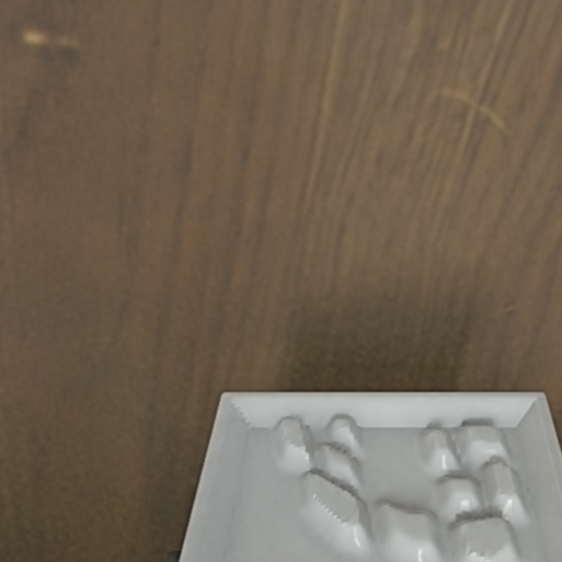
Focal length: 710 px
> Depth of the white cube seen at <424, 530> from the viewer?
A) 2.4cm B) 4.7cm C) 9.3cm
C
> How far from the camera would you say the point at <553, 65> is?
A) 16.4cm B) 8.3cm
A
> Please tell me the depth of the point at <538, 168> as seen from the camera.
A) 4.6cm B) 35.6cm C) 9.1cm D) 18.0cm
D
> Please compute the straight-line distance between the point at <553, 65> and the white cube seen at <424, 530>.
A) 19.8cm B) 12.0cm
B
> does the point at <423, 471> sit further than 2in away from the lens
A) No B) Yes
B
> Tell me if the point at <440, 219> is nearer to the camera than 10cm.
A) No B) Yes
A
